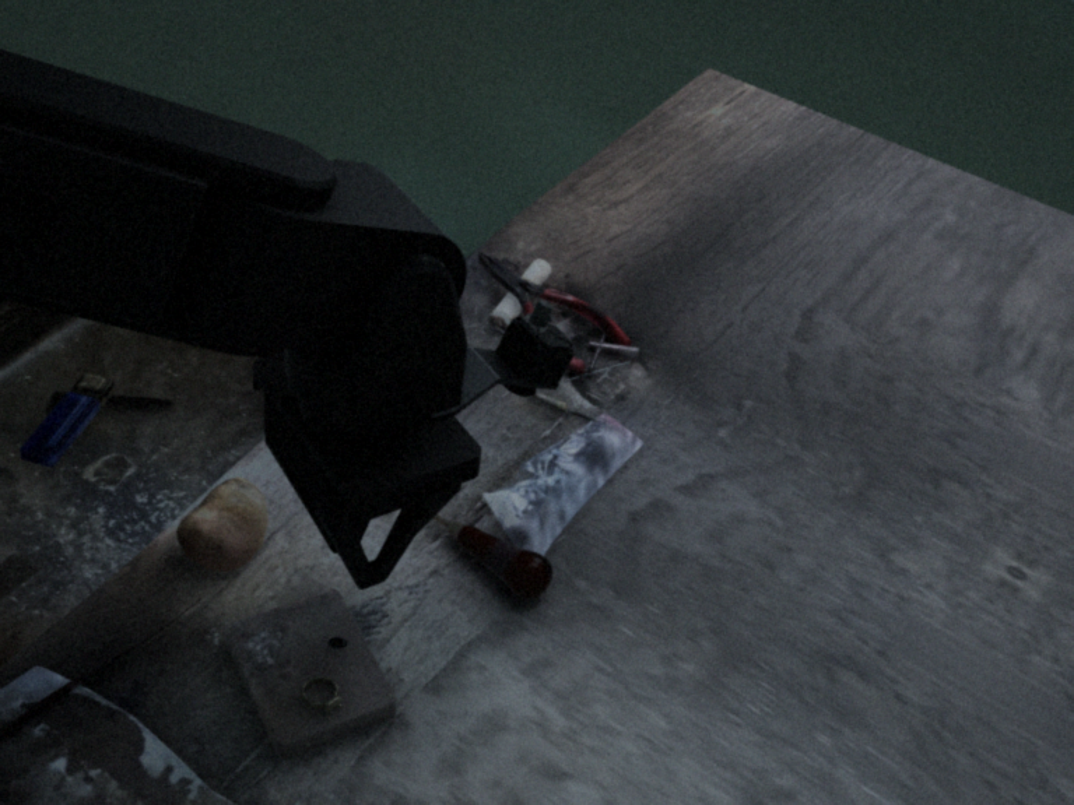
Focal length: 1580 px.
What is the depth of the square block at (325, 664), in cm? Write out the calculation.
True span ≈ 6.1 cm
Edges: (251, 698), (367, 645)
Span in the image = √((367 - 251)² + (698 - 645)²) = 128 px
Distance from the camera = focal length × true span / span in the image = 1580 × 6.1 / 128 = 75.3 cm
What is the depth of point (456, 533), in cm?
83.7
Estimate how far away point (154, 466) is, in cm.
100.6
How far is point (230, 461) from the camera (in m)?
1.012
